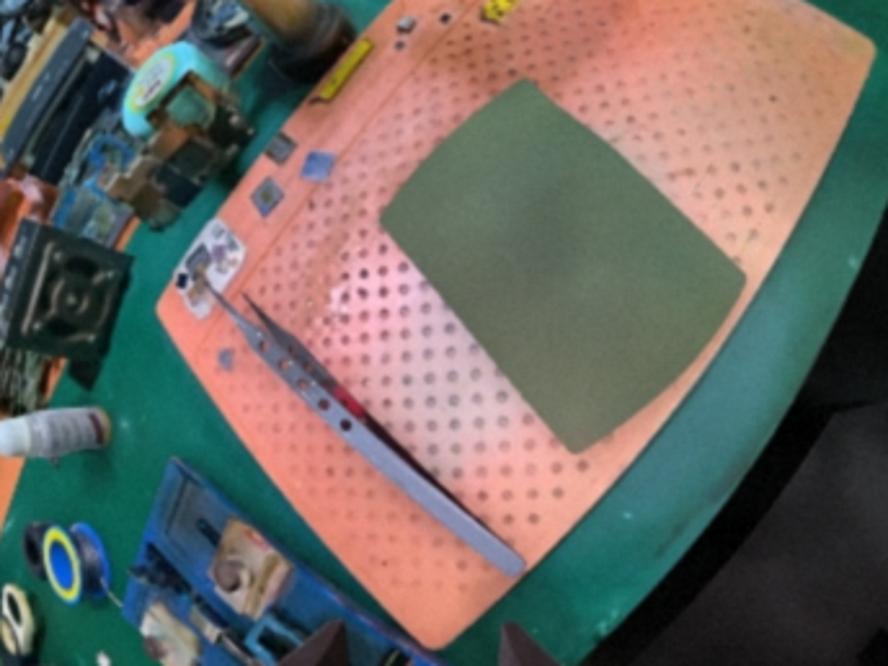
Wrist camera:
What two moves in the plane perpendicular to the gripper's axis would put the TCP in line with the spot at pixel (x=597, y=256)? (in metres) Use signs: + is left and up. (-0.049, 0.083)
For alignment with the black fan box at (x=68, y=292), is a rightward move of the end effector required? No
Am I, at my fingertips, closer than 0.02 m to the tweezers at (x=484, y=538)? No
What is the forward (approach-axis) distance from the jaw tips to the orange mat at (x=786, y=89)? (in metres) 0.049
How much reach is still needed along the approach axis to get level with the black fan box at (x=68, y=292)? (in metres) 0.100
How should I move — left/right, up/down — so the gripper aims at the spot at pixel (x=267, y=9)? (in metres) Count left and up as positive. (0.061, 0.177)
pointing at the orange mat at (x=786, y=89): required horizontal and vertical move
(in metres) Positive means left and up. (-0.117, 0.139)
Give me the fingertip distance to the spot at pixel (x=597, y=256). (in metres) 0.110
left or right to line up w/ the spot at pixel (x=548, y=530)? right
